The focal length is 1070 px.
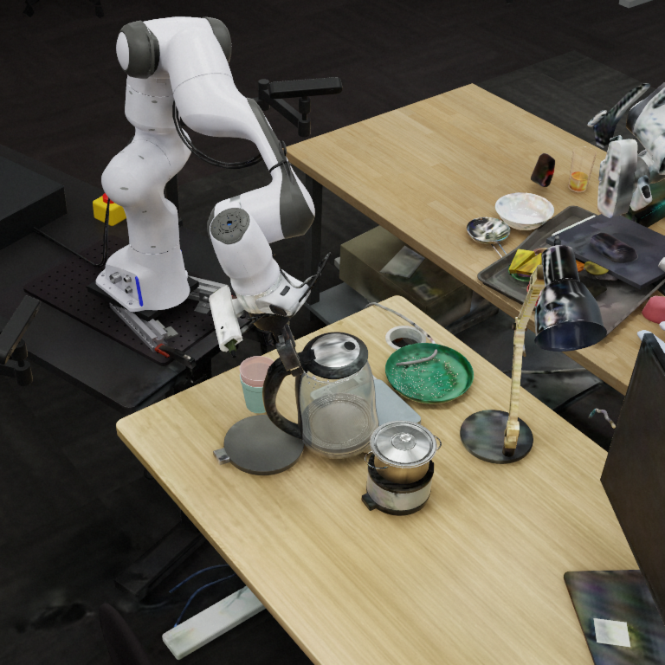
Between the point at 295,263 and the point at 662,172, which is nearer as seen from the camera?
the point at 662,172

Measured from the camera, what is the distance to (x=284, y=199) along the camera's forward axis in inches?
71.14

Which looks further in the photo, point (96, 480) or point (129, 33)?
point (96, 480)

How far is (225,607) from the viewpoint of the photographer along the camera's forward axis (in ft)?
8.765

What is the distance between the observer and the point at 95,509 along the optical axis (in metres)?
2.957

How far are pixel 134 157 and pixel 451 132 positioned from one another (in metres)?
1.445

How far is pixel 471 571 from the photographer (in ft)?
6.233

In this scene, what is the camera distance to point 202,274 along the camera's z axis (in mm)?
2625

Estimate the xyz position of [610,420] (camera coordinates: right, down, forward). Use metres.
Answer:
(0.558, 0.177, 2.145)

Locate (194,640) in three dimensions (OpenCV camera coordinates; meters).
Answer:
(-0.336, 0.748, 2.594)

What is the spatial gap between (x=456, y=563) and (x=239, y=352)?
67.26 inches

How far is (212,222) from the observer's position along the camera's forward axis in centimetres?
176.5

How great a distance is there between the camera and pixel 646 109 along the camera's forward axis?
2.607m

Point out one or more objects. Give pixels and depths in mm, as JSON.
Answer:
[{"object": "kettle", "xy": [339, 397], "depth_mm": 1974}, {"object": "white bowl", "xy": [517, 208], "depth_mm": 2990}]

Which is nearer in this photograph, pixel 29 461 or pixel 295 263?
pixel 29 461

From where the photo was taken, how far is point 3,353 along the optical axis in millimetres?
1854

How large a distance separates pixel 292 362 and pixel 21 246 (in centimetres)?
110.0

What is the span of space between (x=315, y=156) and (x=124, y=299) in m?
1.008
